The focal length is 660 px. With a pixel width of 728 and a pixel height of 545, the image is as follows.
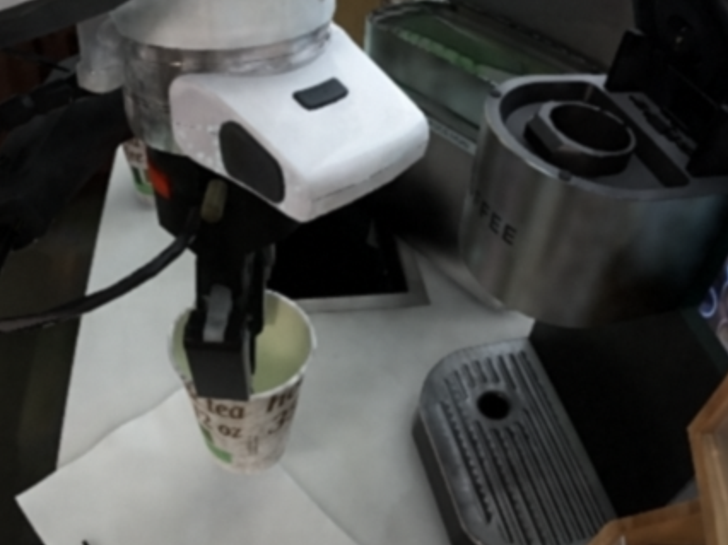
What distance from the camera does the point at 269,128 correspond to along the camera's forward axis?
0.208 metres

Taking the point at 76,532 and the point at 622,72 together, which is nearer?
the point at 622,72

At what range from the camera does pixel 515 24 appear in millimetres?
602

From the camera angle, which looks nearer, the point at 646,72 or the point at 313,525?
the point at 646,72

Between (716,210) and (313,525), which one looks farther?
(313,525)

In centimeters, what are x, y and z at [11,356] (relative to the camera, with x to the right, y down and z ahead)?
(-95.4, 21.9, 159.1)

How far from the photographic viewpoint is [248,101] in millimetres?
212

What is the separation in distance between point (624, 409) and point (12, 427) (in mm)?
1481

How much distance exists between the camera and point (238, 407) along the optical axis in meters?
0.363

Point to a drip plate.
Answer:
[513,453]

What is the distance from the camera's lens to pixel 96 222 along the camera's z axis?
2003mm

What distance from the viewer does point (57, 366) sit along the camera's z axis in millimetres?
1582

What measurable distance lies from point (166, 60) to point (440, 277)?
0.480 m

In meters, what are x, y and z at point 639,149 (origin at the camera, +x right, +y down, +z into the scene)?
(0.153, -0.069, 0.339)

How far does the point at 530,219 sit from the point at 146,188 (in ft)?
1.656

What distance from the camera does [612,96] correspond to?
363 mm

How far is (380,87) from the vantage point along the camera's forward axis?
0.773 ft

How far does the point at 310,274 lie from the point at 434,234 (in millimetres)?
462
